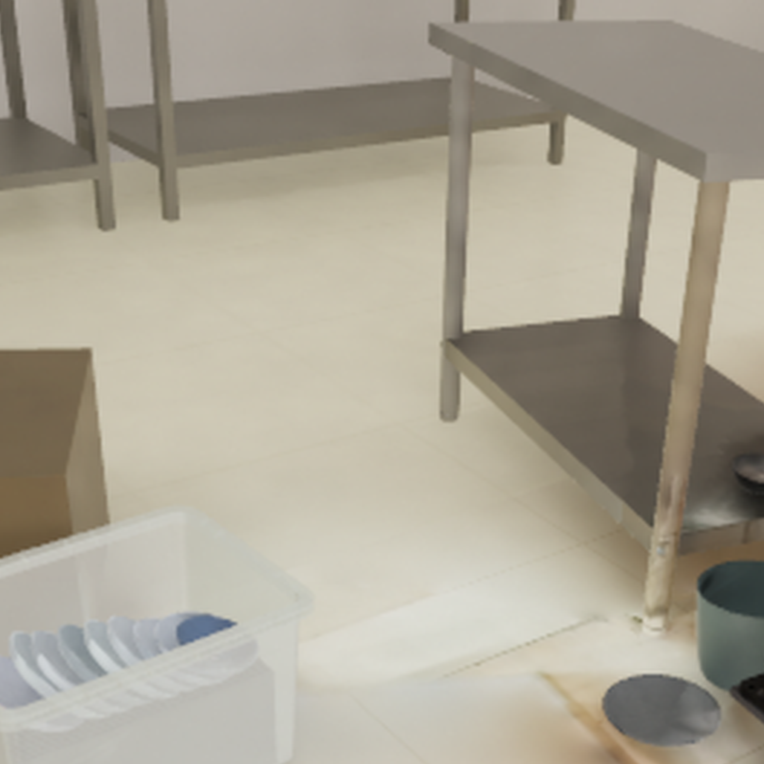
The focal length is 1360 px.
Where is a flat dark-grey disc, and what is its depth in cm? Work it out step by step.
Location: (667, 710)
Edges: (601, 710), (720, 710)
Size in the image = 720 − 601 = 119 px
True size ≈ 18.1 cm
Depth = focal length × true size ÷ size in the image = 1360 × 18.1 ÷ 119 = 206.9 cm
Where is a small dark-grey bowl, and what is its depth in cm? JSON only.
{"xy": [748, 470], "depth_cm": 234.0}
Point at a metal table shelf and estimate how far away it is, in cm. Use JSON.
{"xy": [580, 397], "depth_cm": 259.3}
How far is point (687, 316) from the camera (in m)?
1.962
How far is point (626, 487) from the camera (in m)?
2.281
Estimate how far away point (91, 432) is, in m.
2.200
